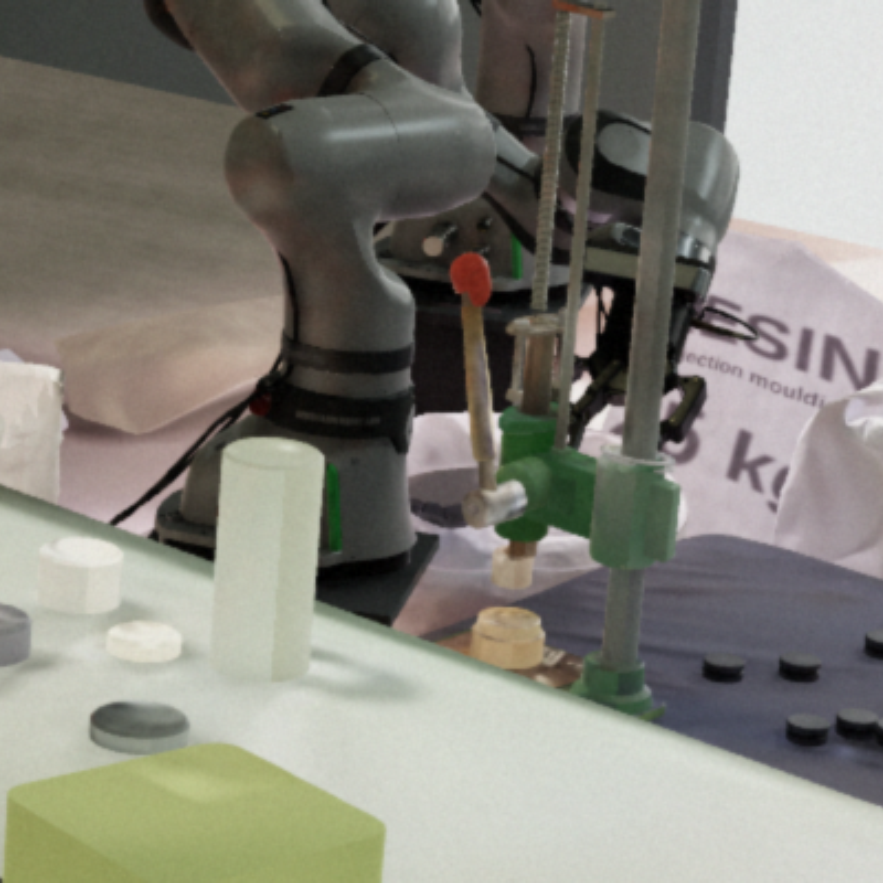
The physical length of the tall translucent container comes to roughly 0.5 feet.
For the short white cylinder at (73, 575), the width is 0.2 feet.
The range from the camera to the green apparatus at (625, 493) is 11.2 feet.
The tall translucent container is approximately 0.2 feet in width.
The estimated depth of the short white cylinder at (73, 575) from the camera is 10.0 feet.
